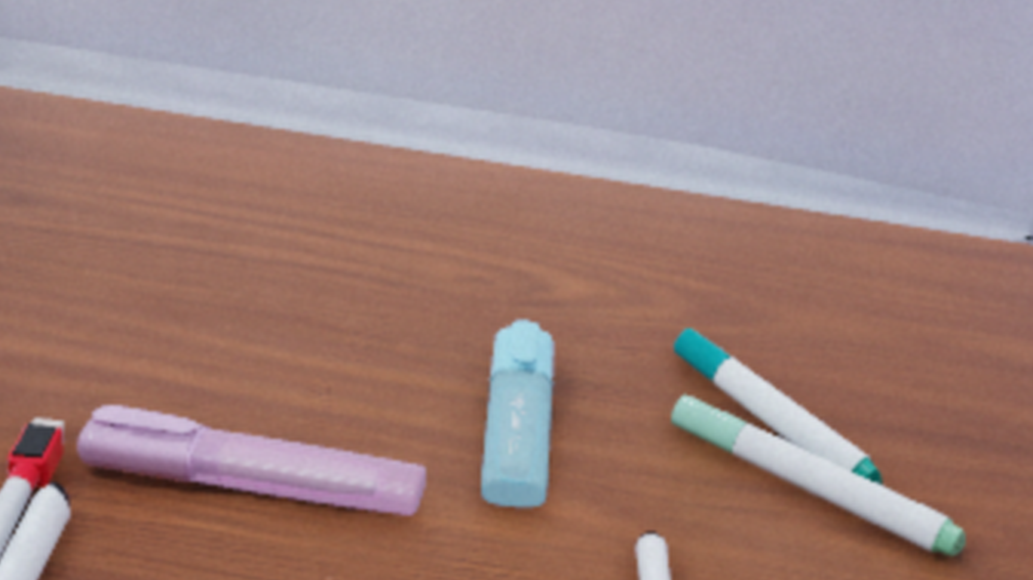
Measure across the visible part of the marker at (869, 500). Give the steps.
Real size ~ 9.4 cm
Endpoints: (736, 436), (963, 546)
Size in pixels = sqrt((963 - 736)**2 + (546 - 436)**2) = 252 px
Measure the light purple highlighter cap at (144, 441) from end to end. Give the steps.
Real size ~ 3.8 cm
Endpoints: (83, 431), (189, 450)
Size in pixels = sqrt((189 - 83)**2 + (450 - 431)**2) = 108 px
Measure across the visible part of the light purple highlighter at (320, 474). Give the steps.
Real size ~ 8.2 cm
Endpoints: (187, 452), (422, 491)
Size in pixels = sqrt((422 - 187)**2 + (491 - 452)**2) = 238 px
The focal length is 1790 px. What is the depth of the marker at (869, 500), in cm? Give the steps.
Distance from the camera = focal length * real size / size in pixels = 1790 * 9.4 / 252 = 66.8 cm
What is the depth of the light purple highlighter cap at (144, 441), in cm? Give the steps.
Distance from the camera = focal length * real size / size in pixels = 1790 * 3.8 / 108 = 63.0 cm
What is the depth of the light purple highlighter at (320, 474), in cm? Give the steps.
Distance from the camera = focal length * real size / size in pixels = 1790 * 8.2 / 238 = 61.7 cm
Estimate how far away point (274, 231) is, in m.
0.827
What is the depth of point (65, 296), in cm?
74.6
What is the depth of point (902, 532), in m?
0.621
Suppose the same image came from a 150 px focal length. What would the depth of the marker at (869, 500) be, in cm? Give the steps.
Distance from the camera = focal length * real size / size in pixels = 150 * 9.4 / 252 = 5.6 cm
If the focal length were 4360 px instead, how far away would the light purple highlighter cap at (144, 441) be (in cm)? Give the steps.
Distance from the camera = focal length * real size / size in pixels = 4360 * 3.8 / 108 = 153.4 cm
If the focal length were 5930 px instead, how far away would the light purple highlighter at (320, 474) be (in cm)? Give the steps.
Distance from the camera = focal length * real size / size in pixels = 5930 * 8.2 / 238 = 204.3 cm
